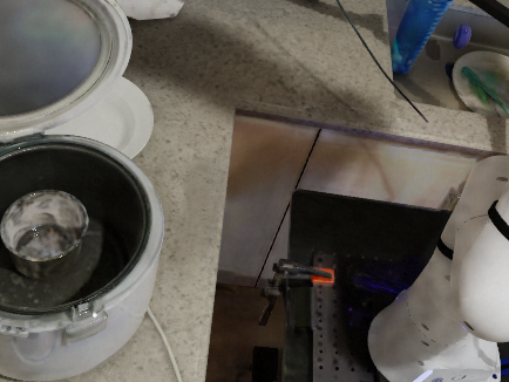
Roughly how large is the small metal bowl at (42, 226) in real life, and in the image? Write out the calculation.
Real size: about 11.6 cm
Edges: (43, 189), (43, 278)
Size in the image = 278 - 189 = 89 px
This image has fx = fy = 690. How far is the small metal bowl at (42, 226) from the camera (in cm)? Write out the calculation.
Distance from the camera = focal length * real size / size in the image = 690 * 11.6 / 89 = 89.9 cm
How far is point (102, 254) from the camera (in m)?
0.978
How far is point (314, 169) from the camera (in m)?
1.520
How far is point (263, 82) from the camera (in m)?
1.384
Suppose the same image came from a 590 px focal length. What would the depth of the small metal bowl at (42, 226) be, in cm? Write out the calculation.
Distance from the camera = focal length * real size / size in the image = 590 * 11.6 / 89 = 76.9 cm
